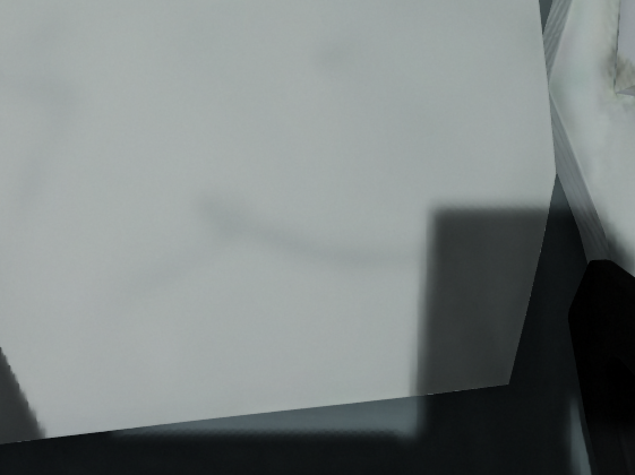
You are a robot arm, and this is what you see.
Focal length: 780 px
Query: Estimate the distance from the camera to the surface at (565, 126).
Result: 13.1 cm.
Query: Check whether the end effector's approach axis comes within 3 cm of the surface at (565, 126). Reply YES or NO.
Result: NO.
Query: The gripper tips — how far from the surface at (408, 26)?
Result: 4.6 cm.
